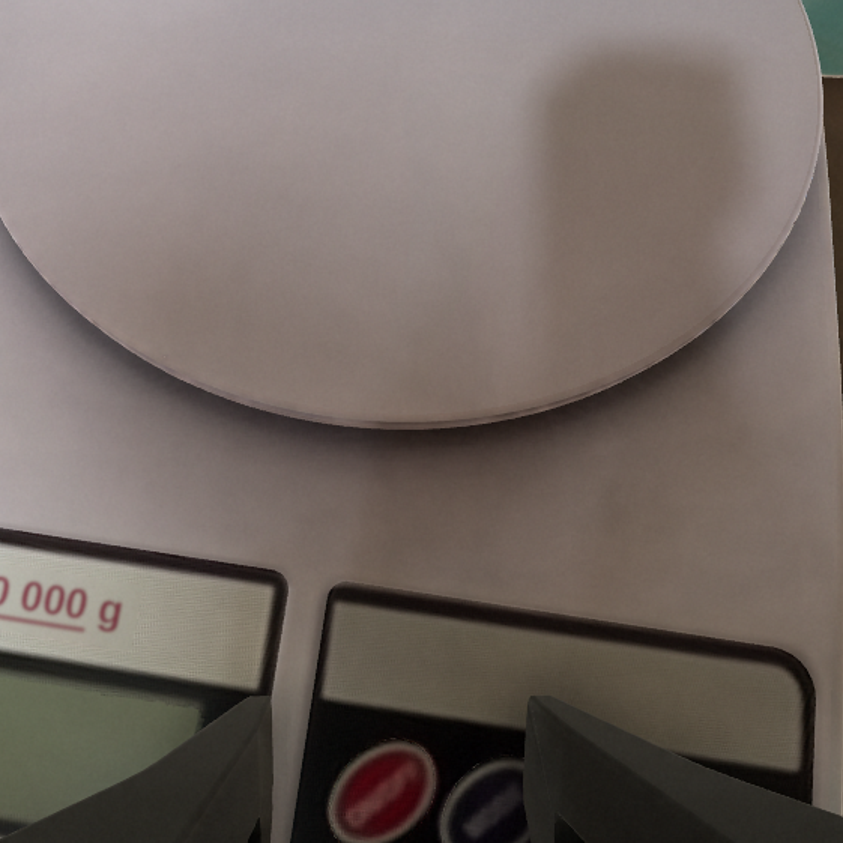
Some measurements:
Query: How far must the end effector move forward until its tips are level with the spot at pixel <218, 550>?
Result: 0.025m
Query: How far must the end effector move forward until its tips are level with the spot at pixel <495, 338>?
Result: 0.029m
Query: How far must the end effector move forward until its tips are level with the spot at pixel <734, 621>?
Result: 0.019m
